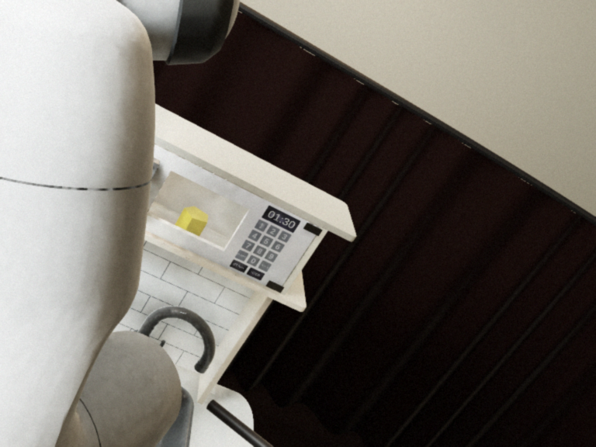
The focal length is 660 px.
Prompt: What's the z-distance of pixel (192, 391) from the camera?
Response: 112 cm

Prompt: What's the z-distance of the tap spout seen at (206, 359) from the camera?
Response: 107 cm

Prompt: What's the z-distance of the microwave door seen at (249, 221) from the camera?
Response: 93 cm

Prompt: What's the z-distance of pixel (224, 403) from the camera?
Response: 114 cm

